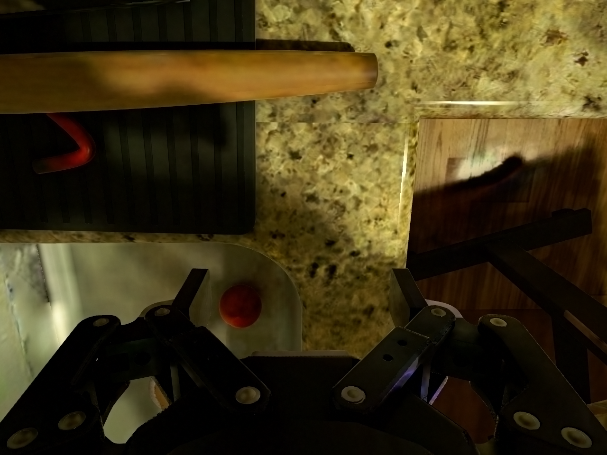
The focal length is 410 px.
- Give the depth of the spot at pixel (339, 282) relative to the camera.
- about 397 millimeters
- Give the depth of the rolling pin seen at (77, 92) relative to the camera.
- about 283 millimeters
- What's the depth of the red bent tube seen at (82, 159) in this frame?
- about 328 millimeters
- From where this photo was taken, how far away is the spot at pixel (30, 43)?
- about 310 millimeters
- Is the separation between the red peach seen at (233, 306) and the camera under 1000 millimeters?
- yes
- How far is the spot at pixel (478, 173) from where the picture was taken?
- about 1301 millimeters
